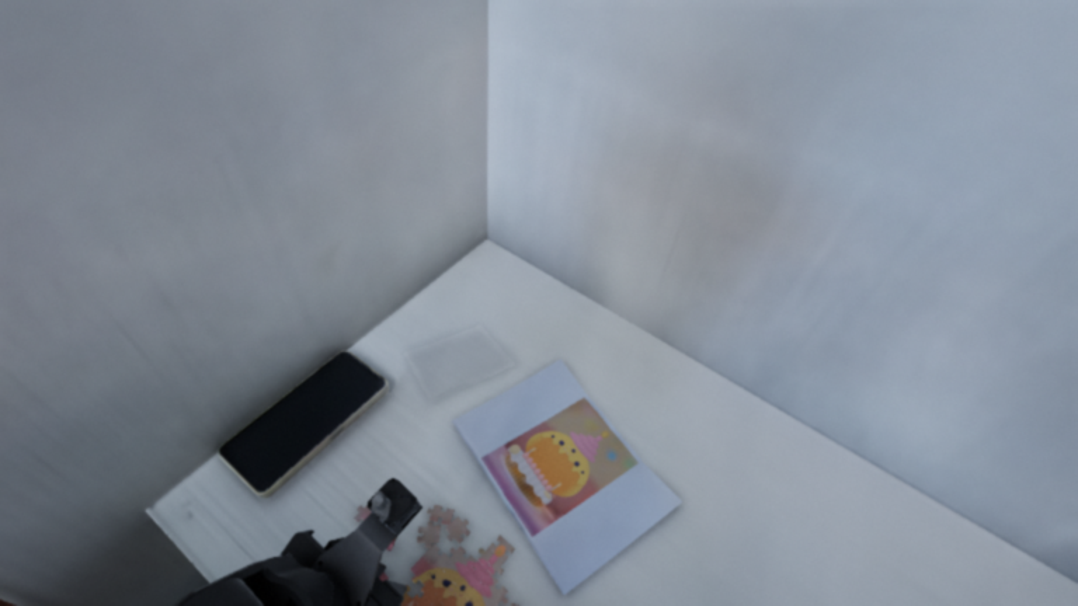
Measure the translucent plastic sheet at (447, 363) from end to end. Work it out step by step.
Real size ≈ 10.5 cm
Edges: (417, 378), (495, 342)
Apparent size = √((495 - 417)² + (378 - 342)²) = 86 px
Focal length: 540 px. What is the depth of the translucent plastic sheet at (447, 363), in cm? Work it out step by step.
Depth = focal length · real size / apparent size = 540 · 10.5 / 86 = 65.9 cm
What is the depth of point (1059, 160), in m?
0.356
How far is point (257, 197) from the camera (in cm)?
44.5
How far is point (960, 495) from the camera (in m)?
0.555
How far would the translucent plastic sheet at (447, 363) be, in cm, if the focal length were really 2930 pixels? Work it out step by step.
Depth = focal length · real size / apparent size = 2930 · 10.5 / 86 = 357.7 cm
